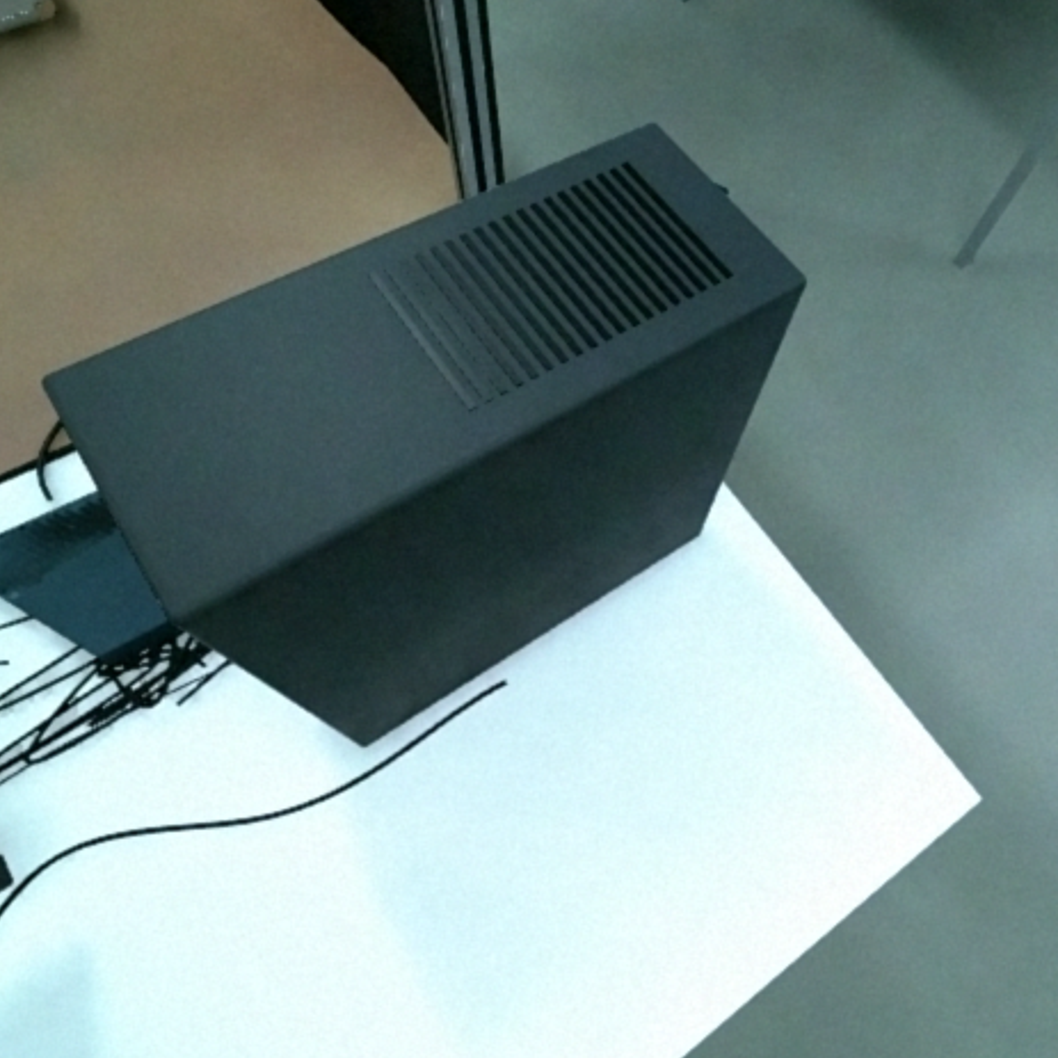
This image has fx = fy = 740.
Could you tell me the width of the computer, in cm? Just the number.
35.7
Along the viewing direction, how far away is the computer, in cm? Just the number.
33.9
